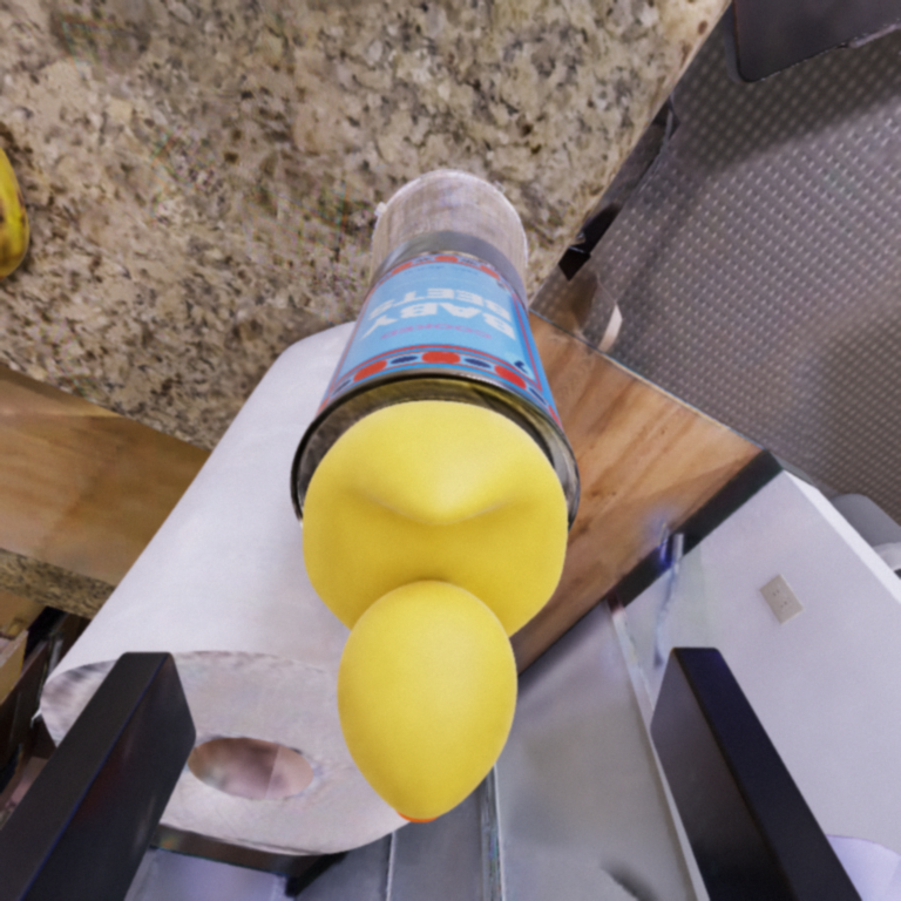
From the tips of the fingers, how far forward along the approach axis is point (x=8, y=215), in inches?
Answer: approximately 11.2 inches
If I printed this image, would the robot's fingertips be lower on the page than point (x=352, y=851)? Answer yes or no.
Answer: no
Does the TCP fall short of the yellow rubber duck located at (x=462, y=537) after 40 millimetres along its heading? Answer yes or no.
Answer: no
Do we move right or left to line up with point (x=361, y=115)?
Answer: left
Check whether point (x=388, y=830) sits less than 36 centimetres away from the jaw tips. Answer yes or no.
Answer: yes
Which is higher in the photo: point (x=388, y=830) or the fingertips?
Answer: the fingertips
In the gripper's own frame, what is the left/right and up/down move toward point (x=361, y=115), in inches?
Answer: left by 1.9 inches, then up by 4.5 inches
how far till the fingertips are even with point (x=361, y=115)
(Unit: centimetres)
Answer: approximately 30.4 centimetres
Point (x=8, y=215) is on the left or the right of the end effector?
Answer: left
